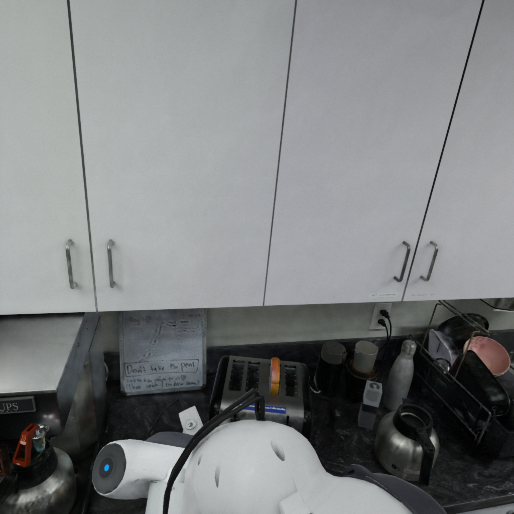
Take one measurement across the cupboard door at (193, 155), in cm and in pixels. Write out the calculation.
True span ≈ 39.4 cm
Edges: (83, 155), (278, 155)
Span in the image = 278 − 83 = 195 px
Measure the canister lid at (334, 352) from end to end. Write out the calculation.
True span ≈ 8.2 cm
Edges: (321, 349), (345, 355)
Span in the image = √((345 − 321)² + (355 − 349)²) = 25 px
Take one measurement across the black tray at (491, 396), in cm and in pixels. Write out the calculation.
True span ≈ 8.5 cm
Edges: (472, 394), (493, 375)
Span in the image = √((493 − 472)² + (394 − 375)²) = 28 px
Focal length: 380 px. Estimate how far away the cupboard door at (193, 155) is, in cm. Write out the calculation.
Depth = focal length × true span / span in the image = 380 × 39.4 / 195 = 76.8 cm
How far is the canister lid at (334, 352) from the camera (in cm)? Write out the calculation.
Depth = focal length × true span / span in the image = 380 × 8.2 / 25 = 124.6 cm
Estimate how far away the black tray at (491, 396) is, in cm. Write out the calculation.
Depth = focal length × true span / span in the image = 380 × 8.5 / 28 = 115.4 cm
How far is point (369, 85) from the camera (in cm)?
80.9
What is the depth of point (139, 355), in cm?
125.6
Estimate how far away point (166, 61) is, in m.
0.714
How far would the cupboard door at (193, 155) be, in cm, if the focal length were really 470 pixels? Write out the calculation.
Depth = focal length × true span / span in the image = 470 × 39.4 / 195 = 95.0 cm
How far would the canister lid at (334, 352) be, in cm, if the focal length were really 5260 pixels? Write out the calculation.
Depth = focal length × true span / span in the image = 5260 × 8.2 / 25 = 1725.3 cm
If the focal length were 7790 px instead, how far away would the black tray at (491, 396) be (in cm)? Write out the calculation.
Depth = focal length × true span / span in the image = 7790 × 8.5 / 28 = 2364.8 cm
